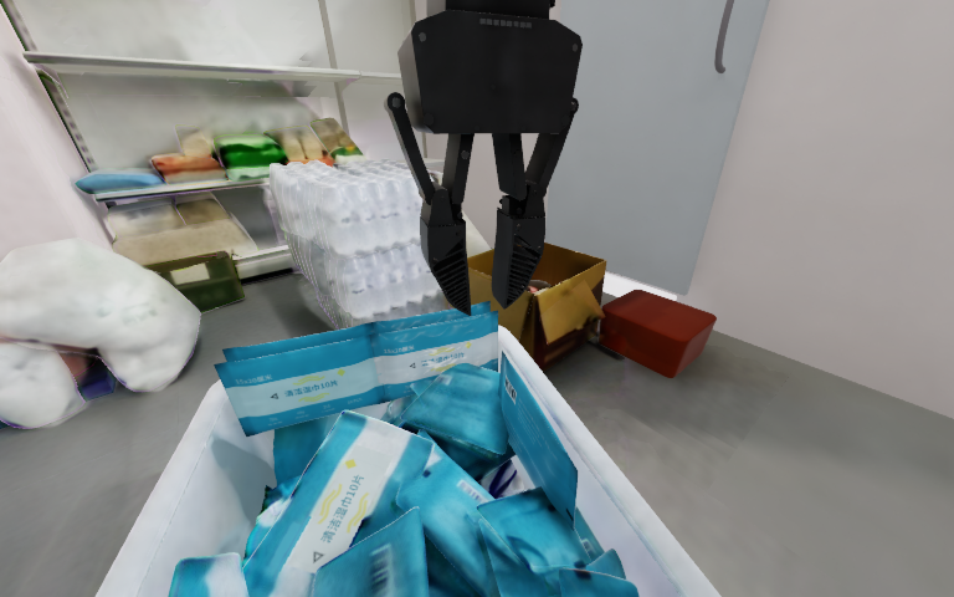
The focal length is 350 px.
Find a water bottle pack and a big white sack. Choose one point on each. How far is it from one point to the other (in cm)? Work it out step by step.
Water bottle pack: pixel (368, 198), depth: about 104.3 cm
Big white sack: pixel (157, 343), depth: about 112.0 cm
Gap in the image plane: about 83.7 cm
Depth gap = 112.0 - 104.3 = 7.7 cm
Total distance = sqrt(gap in the image plane^2 + depth gap^2) = sqrt(83.7^2 + 7.7^2) = 84.1 cm
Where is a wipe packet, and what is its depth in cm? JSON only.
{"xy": [266, 403], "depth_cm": 32.4}
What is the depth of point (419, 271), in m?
1.194
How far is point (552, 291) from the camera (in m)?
1.053
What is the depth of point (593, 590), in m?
0.185
